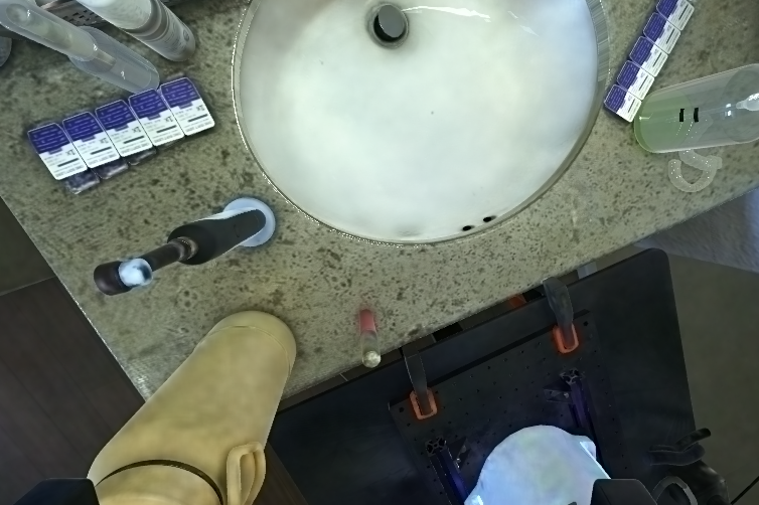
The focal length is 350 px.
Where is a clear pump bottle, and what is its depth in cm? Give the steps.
Position in the image: (733, 93)
Edge pixels: (733, 69), (752, 140)
Size in pixels = √((752 − 733)² + (140 − 69)²) = 73 px
Physical size ≈ 7.1 cm
Distance from the camera = focal length × physical size ÷ size in pixels = 350 × 7.1 ÷ 73 = 34.0 cm
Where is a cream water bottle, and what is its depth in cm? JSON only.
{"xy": [238, 383], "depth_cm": 26.6}
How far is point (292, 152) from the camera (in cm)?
44.6
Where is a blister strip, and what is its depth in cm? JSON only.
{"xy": [124, 139], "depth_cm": 32.4}
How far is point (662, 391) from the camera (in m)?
0.562
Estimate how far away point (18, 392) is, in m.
1.097
